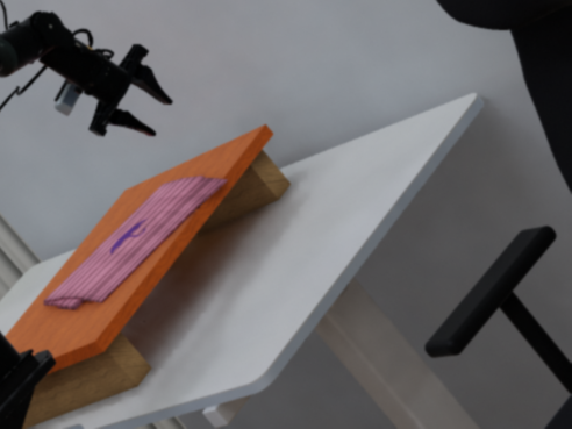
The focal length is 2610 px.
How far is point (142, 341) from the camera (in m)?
3.837
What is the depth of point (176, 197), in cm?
390.9
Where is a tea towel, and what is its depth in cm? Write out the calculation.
Pixel: (114, 262)
Edge pixels: (65, 309), (201, 175)
Apparent size = sqrt((201 - 65)**2 + (309 - 175)**2) = 191 px
Actual size ~ 28.8 cm
Depth = focal length * actual size / apparent size = 2610 * 28.8 / 191 = 393.5 cm
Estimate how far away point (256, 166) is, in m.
3.946
